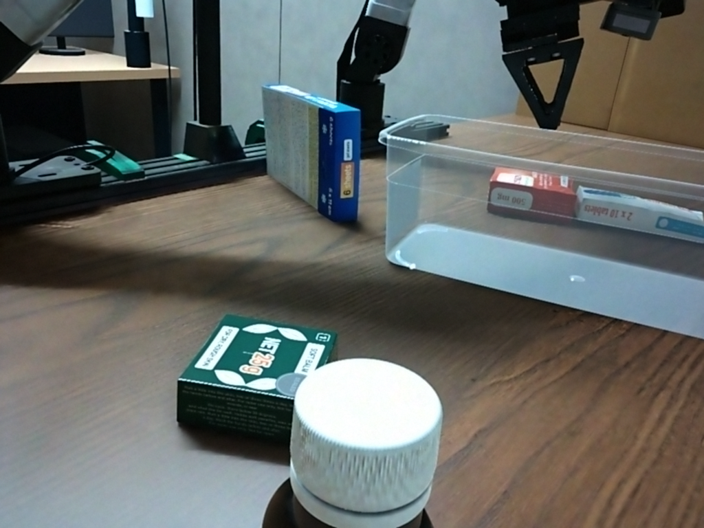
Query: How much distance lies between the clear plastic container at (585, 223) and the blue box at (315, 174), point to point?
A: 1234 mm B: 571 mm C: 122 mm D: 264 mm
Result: D
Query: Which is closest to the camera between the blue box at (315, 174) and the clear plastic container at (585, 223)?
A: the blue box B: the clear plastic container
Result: B
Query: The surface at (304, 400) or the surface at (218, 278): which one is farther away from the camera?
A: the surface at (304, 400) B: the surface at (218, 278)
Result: B
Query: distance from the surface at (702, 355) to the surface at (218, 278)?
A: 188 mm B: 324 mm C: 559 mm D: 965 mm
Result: B
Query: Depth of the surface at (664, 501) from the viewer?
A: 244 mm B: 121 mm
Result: A
